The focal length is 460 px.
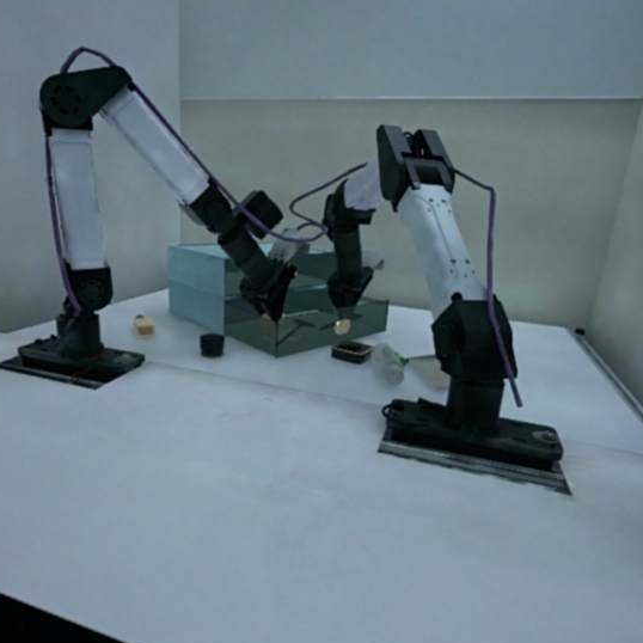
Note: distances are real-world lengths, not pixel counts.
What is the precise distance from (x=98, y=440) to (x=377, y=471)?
1.034ft

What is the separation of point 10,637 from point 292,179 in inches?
48.41

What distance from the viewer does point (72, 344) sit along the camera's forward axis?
703 mm

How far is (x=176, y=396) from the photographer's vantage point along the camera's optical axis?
2.098 feet

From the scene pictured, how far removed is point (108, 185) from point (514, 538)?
1.166m

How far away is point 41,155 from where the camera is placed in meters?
0.958

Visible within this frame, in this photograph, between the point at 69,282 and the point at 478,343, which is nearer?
the point at 478,343

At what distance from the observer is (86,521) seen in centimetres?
38.6

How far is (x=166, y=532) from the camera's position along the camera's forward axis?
1.250 feet

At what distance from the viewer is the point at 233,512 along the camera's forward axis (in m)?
0.412

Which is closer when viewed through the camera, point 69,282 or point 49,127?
point 49,127

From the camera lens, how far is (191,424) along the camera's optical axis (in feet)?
1.848

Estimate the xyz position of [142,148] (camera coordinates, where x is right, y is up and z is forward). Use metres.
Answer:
(-0.271, 0.260, 0.696)

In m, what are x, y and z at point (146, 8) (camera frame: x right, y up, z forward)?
(-0.458, 0.813, 1.211)

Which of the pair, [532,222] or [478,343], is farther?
[532,222]

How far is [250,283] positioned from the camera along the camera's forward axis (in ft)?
2.881

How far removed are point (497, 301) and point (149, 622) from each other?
479 millimetres
